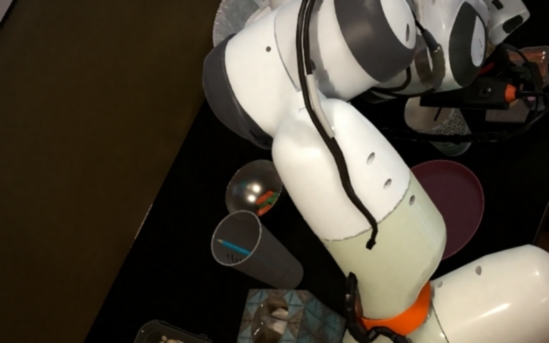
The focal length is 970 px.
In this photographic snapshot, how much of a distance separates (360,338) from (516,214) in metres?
0.656

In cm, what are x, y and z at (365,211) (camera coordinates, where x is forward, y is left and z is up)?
(87.4, -8.2, -3.6)

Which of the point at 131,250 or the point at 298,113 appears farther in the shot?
the point at 131,250

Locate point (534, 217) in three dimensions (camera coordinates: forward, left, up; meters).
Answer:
(1.509, -0.404, -0.072)

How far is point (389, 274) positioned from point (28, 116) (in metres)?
0.992

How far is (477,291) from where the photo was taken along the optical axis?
0.963 m

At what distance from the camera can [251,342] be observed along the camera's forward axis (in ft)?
4.987

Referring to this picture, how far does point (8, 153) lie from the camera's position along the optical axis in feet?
5.588

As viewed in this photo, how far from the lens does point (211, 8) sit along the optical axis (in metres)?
2.008

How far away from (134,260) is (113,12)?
489 mm

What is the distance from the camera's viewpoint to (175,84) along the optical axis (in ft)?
6.465

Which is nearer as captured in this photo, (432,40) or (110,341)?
(432,40)

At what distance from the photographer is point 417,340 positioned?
965mm

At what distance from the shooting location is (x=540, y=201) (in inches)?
59.69

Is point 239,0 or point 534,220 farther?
point 239,0

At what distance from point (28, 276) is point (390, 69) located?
1093 mm

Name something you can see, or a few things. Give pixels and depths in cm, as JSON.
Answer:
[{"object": "tall plastic cup", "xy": [260, 265], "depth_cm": 158.7}]

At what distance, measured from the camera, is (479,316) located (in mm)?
956
